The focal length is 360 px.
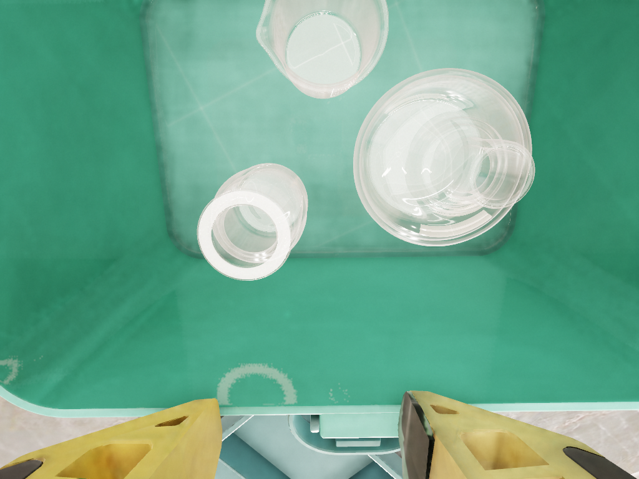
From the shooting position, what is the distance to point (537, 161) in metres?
0.187

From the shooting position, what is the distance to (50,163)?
0.121 m

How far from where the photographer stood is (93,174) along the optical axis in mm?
143

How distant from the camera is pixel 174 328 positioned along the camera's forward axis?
0.460 ft

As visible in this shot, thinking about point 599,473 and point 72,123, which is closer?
point 599,473

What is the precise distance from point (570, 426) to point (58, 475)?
0.312 metres

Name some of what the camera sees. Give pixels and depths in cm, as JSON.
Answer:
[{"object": "clear bottle", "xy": [234, 224], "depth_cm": 19.1}, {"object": "clear glass flask", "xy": [457, 163], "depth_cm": 12.4}]

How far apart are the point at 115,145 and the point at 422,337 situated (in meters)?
0.151

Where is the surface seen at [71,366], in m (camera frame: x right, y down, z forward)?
(-0.079, 0.041, 0.115)

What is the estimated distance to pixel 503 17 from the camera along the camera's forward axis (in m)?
0.183

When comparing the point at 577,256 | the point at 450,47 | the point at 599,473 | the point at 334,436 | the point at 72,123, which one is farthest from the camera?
the point at 450,47

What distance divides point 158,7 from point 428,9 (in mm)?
136

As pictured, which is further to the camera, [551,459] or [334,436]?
[334,436]

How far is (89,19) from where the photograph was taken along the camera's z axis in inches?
5.55

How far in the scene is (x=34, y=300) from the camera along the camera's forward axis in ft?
0.375

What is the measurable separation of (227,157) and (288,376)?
0.434ft

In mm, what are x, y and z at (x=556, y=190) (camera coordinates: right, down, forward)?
(114, -24, 173)

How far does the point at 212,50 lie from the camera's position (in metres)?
0.186
